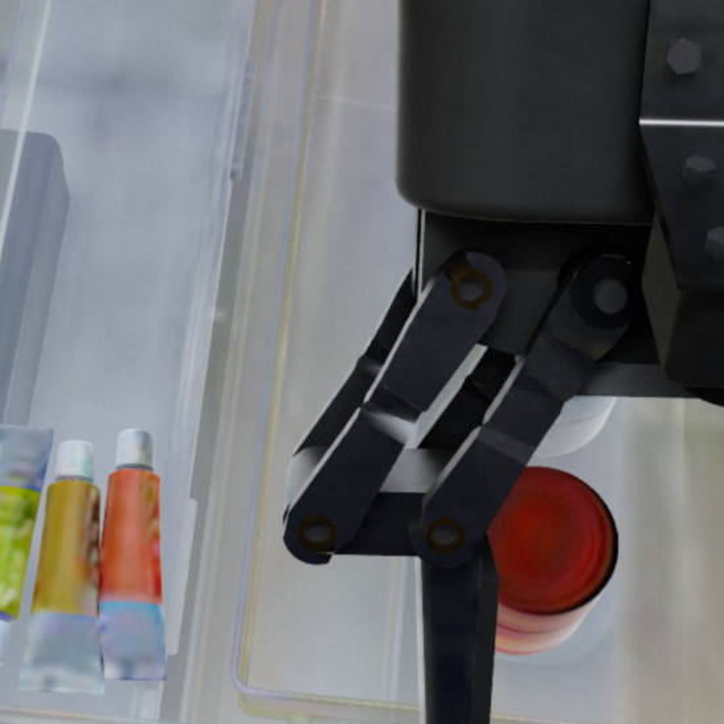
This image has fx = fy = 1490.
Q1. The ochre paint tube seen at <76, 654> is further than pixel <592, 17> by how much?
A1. around 152 mm

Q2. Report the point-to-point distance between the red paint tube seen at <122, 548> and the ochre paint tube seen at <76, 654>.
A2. around 28 mm

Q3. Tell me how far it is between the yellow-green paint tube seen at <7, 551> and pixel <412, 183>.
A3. around 185 mm

